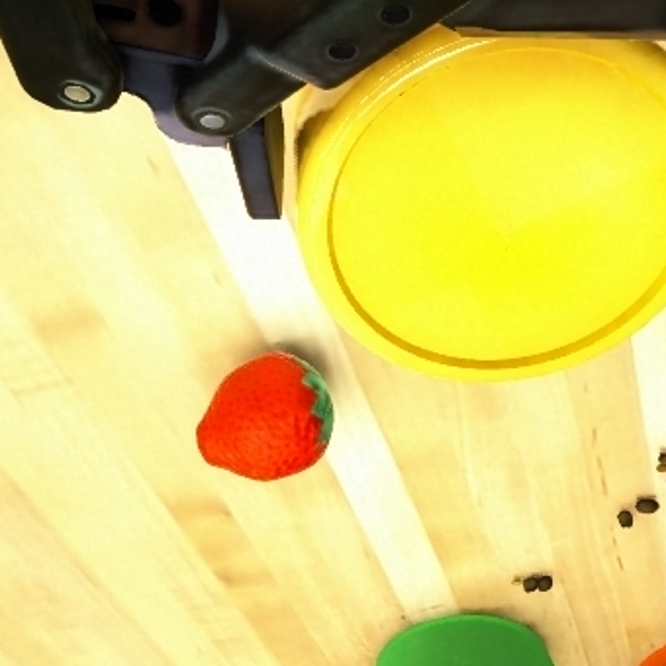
Query: how far should the hand go to the side and up or down to be in front of the red toy
Measure in inches.
Result: left: 2.4 inches, then down: 1.5 inches
Query: If you want to line up with the spot at (210, 449), is it a left or a right move?
Result: left
Query: Compute the distance along the gripper's forward axis from the finger tips to the red toy. Measure in inches.
Result: around 3.8 inches
Query: Is the spot at (77, 565) left or right of the gripper, and by how much, in inches?
Result: left: 5.9 inches
Query: Estimate the distance from the camera to the green bowl seen at (416, 659). Measure in inches.
Result: around 14.0 inches
Query: In the gripper's camera frame: up or down to point at the green bowl seen at (416, 659)?
Result: down
